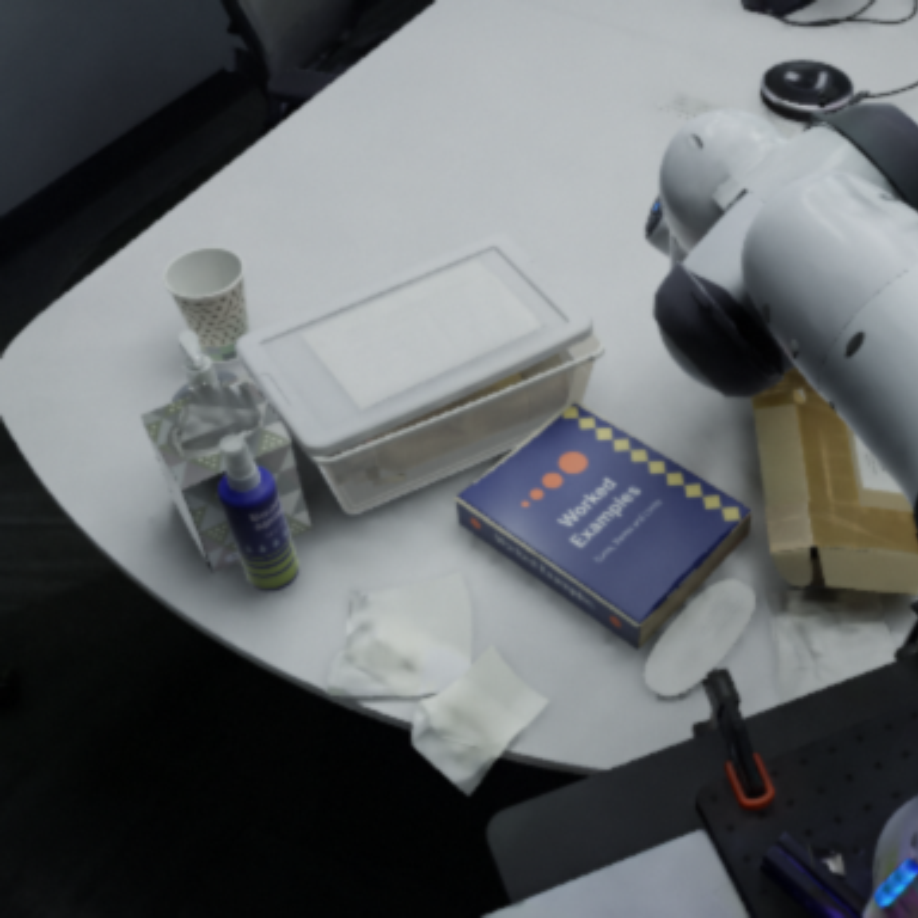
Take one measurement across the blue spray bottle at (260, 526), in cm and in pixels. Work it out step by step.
Real size ≈ 5.1 cm
Opposite edges: (232, 536), (285, 518)
Size in the image = √((285 - 232)² + (536 - 518)²) = 56 px
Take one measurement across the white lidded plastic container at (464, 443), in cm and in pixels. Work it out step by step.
Real size ≈ 30.2 cm
Opposite edges: (330, 487), (592, 372)
Size in the image = √((592 - 330)² + (487 - 372)²) = 286 px
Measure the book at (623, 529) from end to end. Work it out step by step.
Real size ≈ 24.4 cm
Opposite edges: (511, 450), (700, 584)
Size in the image = √((700 - 511)² + (584 - 450)²) = 232 px
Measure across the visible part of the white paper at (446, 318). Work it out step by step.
Real size ≈ 21.2 cm
Opposite edges: (332, 371), (509, 290)
Size in the image = √((509 - 332)² + (371 - 290)²) = 195 px
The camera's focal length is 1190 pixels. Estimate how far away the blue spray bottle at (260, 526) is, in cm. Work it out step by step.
Distance from the camera = focal length × real size / size in the image = 1190 × 5.1 / 56 = 108.4 cm
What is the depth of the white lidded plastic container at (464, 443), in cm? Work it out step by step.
Distance from the camera = focal length × real size / size in the image = 1190 × 30.2 / 286 = 125.7 cm
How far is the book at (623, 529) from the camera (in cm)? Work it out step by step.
Distance from the camera = focal length × real size / size in the image = 1190 × 24.4 / 232 = 125.2 cm
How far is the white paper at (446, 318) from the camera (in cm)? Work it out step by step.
Distance from the camera = focal length × real size / size in the image = 1190 × 21.2 / 195 = 129.4 cm
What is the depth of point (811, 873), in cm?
83.1
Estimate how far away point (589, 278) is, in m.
1.51
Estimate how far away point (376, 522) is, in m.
1.24
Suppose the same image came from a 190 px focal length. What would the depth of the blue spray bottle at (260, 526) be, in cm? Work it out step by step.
Distance from the camera = focal length × real size / size in the image = 190 × 5.1 / 56 = 17.3 cm
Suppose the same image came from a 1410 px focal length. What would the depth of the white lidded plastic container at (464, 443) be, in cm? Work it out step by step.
Distance from the camera = focal length × real size / size in the image = 1410 × 30.2 / 286 = 148.9 cm
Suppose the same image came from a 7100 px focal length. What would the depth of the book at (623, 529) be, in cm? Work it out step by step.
Distance from the camera = focal length × real size / size in the image = 7100 × 24.4 / 232 = 746.7 cm
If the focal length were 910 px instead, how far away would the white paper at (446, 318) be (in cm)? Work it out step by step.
Distance from the camera = focal length × real size / size in the image = 910 × 21.2 / 195 = 98.9 cm
